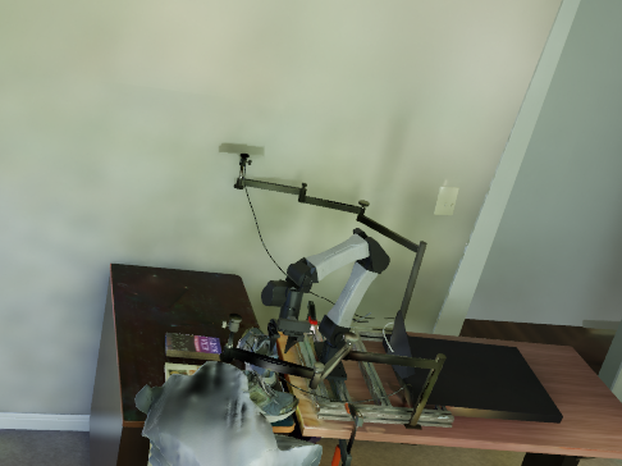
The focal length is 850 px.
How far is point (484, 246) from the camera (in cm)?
334.9
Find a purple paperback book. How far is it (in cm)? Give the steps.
Position in the image: (206, 351)
Edges: (165, 344), (221, 349)
Size in pixels = sqrt((221 - 165)^2 + (349 - 344)^2) = 56 px
True size ≈ 17.3 cm
Distance = focal length * true size / size in pixels = 850 * 17.3 / 56 = 262.6 cm
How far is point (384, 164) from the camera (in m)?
3.13
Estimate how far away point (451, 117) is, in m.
3.10
